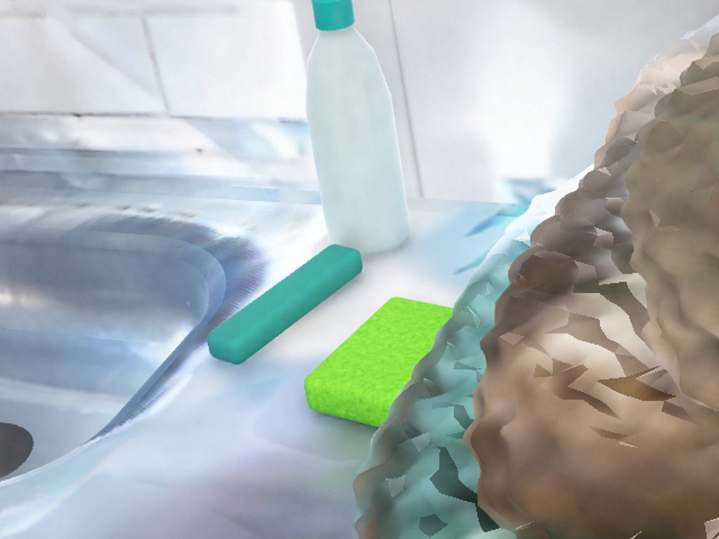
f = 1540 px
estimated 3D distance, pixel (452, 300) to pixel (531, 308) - 362 millimeters
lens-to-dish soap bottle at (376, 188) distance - 1096 millimeters
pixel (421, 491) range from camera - 736 millimeters
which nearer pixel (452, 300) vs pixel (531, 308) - Pixel (531, 308)
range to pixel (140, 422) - 978 millimeters
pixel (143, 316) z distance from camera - 1216 millimeters
